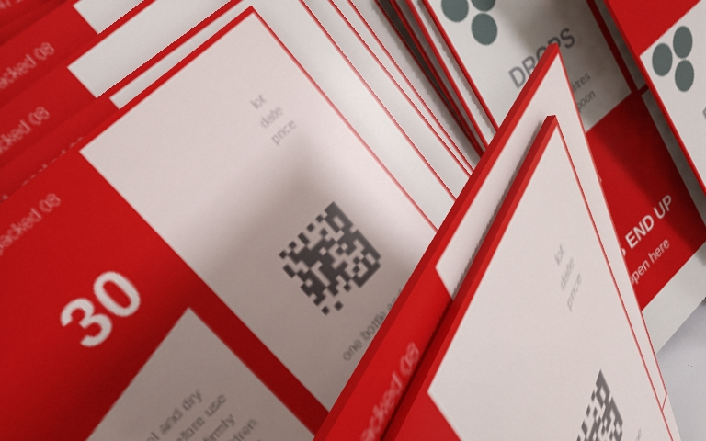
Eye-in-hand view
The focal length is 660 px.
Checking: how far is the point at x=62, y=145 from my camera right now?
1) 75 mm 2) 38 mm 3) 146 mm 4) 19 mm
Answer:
3) 146 mm
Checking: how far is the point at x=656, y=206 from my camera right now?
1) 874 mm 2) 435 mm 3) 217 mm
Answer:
3) 217 mm
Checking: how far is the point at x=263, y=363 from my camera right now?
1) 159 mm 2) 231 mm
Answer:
1) 159 mm
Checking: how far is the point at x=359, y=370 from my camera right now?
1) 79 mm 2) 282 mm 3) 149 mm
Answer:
1) 79 mm
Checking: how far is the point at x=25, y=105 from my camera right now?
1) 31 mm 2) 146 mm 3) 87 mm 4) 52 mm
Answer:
2) 146 mm
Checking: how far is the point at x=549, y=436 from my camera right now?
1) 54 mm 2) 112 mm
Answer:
2) 112 mm
